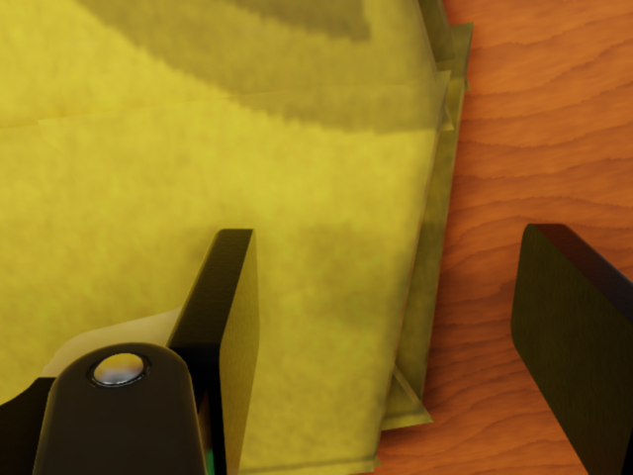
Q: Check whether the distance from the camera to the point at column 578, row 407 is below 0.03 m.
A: No.
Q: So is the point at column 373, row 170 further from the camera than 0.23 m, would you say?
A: No.
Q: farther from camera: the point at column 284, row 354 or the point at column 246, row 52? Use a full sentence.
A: The point at column 284, row 354 is the more distant one.
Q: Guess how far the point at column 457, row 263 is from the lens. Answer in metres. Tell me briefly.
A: It's about 0.135 m away.
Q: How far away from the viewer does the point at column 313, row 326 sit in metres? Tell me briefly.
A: It's roughly 0.121 m from the lens.
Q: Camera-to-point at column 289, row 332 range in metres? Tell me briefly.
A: Looks like 0.122 m.
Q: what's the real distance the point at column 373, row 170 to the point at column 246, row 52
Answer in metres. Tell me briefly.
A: Around 0.031 m, point to point.
